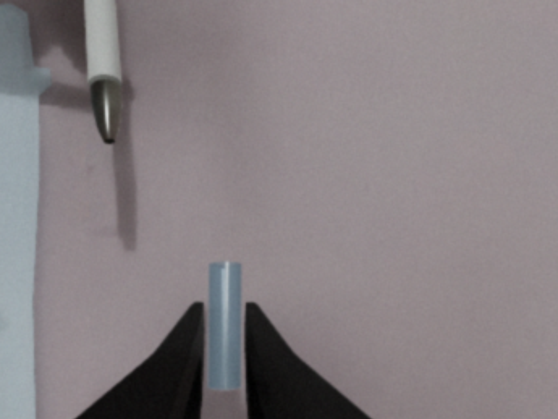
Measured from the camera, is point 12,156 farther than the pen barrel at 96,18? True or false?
True.
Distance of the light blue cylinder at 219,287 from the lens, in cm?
10.6 centimetres.
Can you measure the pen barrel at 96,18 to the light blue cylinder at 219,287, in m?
0.081 metres.
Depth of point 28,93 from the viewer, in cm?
16.7 centimetres.
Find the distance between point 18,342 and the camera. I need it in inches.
5.3 inches.
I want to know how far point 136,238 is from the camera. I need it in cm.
15.8 centimetres.
